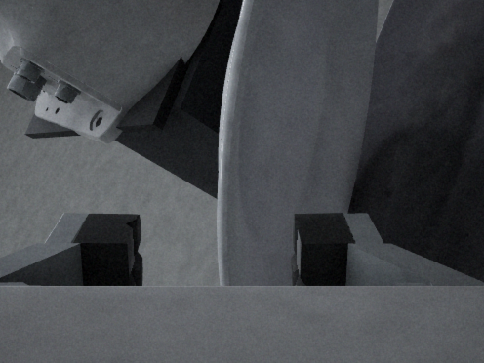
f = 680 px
Along the gripper frame's vertical axis, how far is pixel column 133, row 11 from where the gripper points? 19 mm up
How far must I translate sideways so my jaws align with pixel column 133, row 11? 59 mm to the left
Pick whichever of pixel column 241, row 46 and pixel column 435, row 50 is closer to the fingertips. pixel column 241, row 46
how much further does the gripper need to advance to be level with pixel column 133, row 11 309 mm
